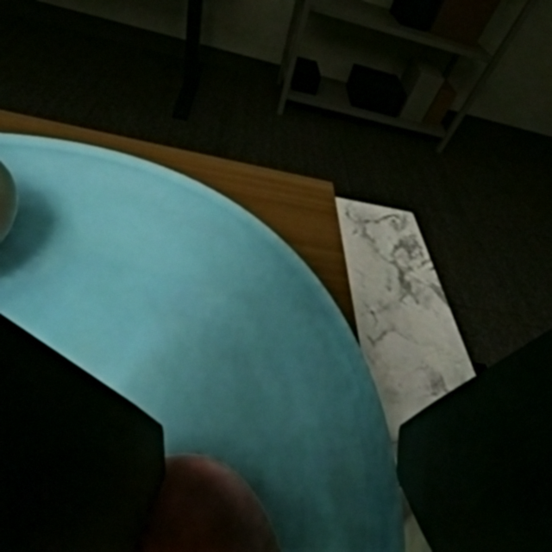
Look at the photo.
Operator: Would moving the gripper 0.06 metres in its pointing direction leave it still before point (332, 496)? True or false?
Robot: False.
Operator: the depth at point (269, 314)? Round it. Use a full sentence.
Robot: Along the camera's viewing axis, point (269, 314) is 0.15 metres out.
Operator: Say how far the tool tip is from point (193, 155). Round it. Use a full sentence.
Robot: From the end effector fingertips to point (193, 155) it is 0.19 metres.
Operator: Which way, up or down in the wrist camera picture, should the jaws move so they point straight at point (332, 496)? Use a full sentence.
Robot: Judging by the wrist camera, the tool tip reaches alignment with point (332, 496) by moving down.
Operator: Left or right of the claw is point (332, 496)? Use a full sentence.
Robot: To grasp point (332, 496), the jaws have to slide right.
